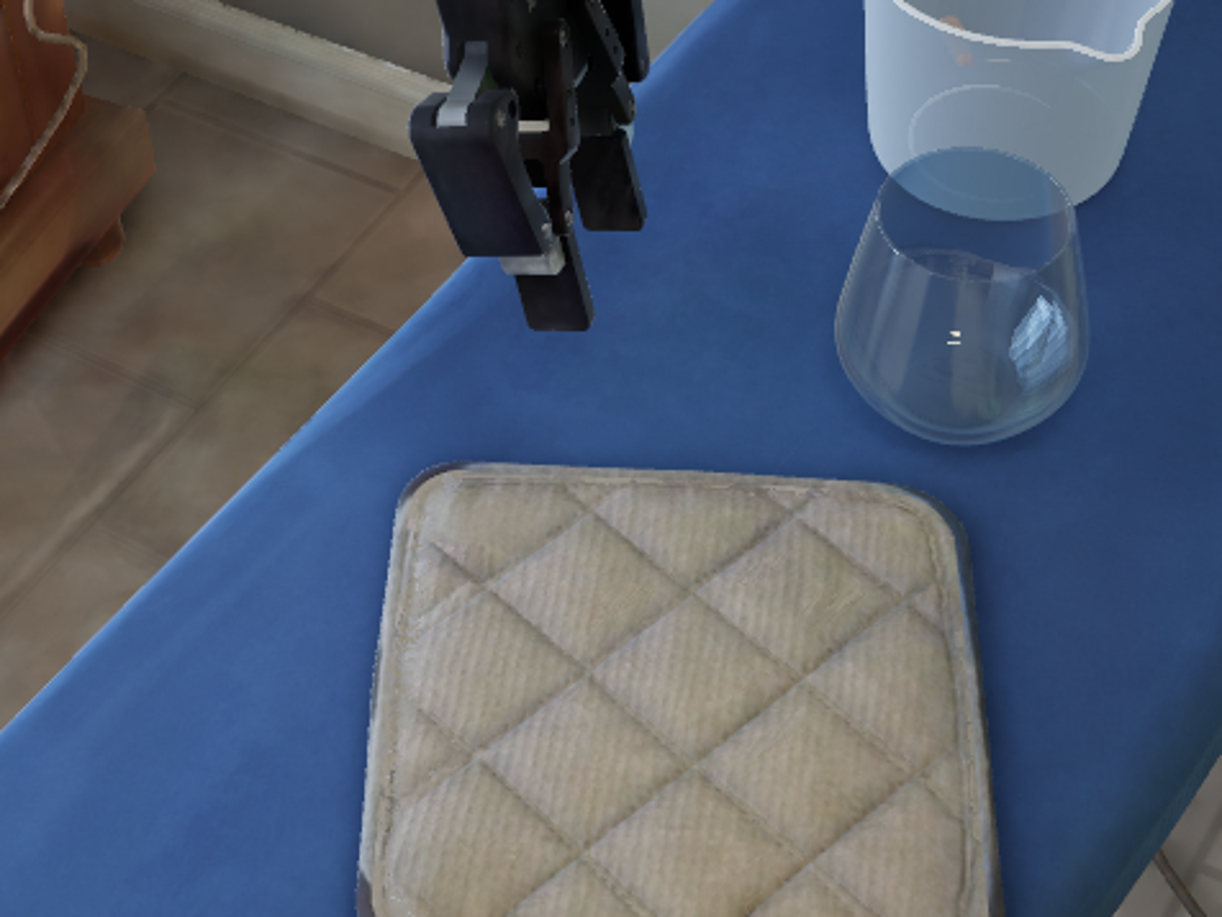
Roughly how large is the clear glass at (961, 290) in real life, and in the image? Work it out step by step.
Real size ~ 11.1 cm
Endpoints: (961, 146), (961, 443)
Apparent size = 443 - 146 = 297 px
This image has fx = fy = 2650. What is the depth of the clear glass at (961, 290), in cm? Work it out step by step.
Depth = focal length * real size / apparent size = 2650 * 11.1 / 297 = 99.0 cm
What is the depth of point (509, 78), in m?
0.802
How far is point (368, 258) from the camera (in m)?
2.452
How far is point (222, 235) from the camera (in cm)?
250.3
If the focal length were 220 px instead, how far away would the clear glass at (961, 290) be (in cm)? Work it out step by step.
Depth = focal length * real size / apparent size = 220 * 11.1 / 297 = 8.2 cm
